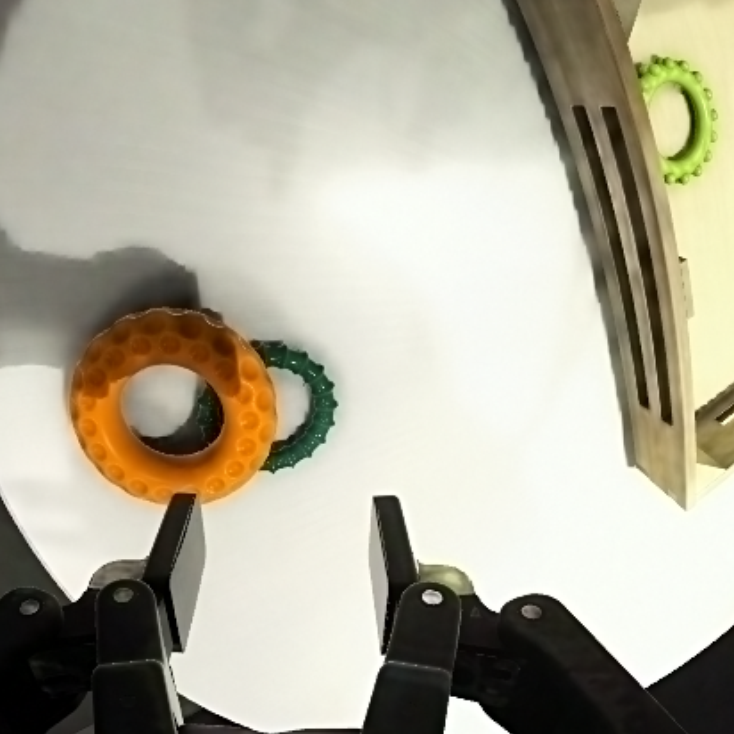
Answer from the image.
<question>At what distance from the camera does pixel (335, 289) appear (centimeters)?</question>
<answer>Close to 25 cm.</answer>
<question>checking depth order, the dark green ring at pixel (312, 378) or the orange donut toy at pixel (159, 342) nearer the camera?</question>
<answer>The orange donut toy, I think.</answer>
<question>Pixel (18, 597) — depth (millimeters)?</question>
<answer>It's 90 mm away.</answer>
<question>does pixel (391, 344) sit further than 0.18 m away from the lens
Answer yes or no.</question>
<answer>Yes</answer>
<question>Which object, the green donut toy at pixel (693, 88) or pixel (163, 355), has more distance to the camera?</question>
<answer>The green donut toy at pixel (693, 88) sits farther back.</answer>
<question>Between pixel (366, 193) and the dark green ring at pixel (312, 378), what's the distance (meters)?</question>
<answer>roughly 0.08 m</answer>
